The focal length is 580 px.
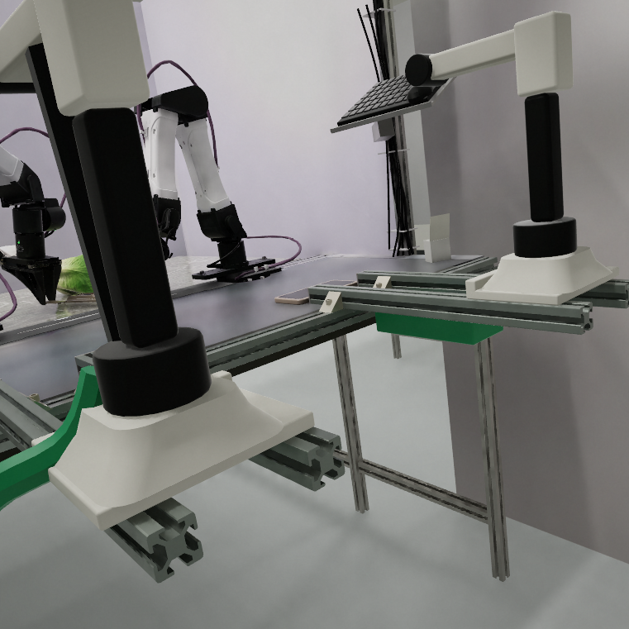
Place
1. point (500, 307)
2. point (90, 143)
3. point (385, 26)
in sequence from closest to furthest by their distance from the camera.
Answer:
1. point (90, 143)
2. point (500, 307)
3. point (385, 26)

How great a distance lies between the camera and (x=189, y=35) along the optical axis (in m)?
1.816

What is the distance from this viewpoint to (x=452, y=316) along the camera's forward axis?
29.61 inches

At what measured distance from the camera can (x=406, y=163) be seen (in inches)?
50.86

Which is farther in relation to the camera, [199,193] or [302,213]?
[302,213]

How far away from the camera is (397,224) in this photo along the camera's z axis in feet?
4.355

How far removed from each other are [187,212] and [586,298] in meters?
1.627

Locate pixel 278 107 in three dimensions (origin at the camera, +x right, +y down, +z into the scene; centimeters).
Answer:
(-9.7, -56.5, 158.5)

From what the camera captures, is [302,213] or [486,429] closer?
[486,429]

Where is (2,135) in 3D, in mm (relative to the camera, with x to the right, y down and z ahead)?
(-941, -540, 1752)

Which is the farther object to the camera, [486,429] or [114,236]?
[486,429]

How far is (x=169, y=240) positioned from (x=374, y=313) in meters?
1.360

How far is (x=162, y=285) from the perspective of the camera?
1.203ft

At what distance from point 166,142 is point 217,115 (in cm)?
67.8

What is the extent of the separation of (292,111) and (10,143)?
0.892 metres

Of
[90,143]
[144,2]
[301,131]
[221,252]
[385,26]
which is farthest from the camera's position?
[144,2]

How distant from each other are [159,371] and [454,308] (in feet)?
1.609

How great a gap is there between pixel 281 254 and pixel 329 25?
0.645m

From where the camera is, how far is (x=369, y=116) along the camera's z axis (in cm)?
107.2

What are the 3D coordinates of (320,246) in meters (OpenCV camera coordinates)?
(0.016, -0.187, 1.606)

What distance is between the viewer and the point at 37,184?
1.237m

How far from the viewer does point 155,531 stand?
0.317 metres

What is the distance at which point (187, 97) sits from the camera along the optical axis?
119.7 centimetres
